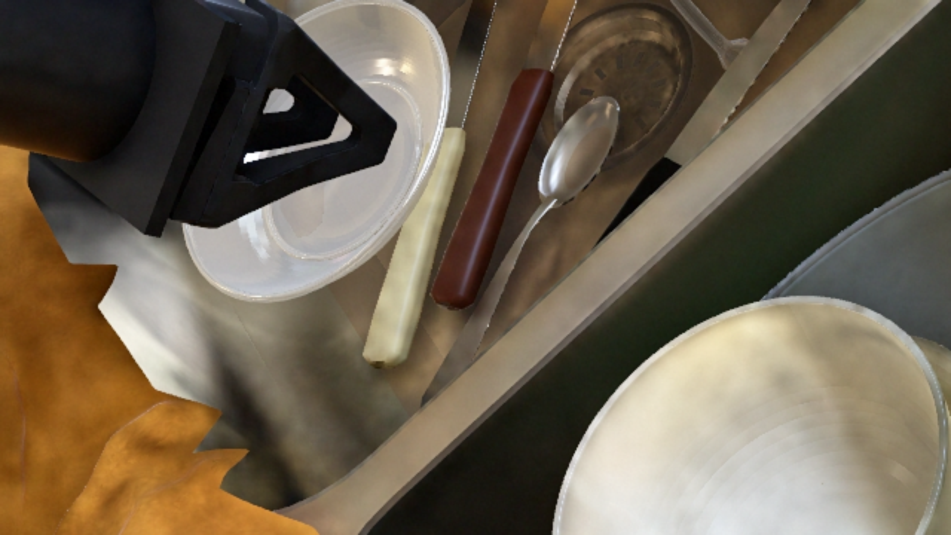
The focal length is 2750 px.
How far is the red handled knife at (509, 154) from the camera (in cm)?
96.2
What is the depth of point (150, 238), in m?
1.022
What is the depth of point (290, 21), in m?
0.794
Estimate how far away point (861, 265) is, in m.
0.736
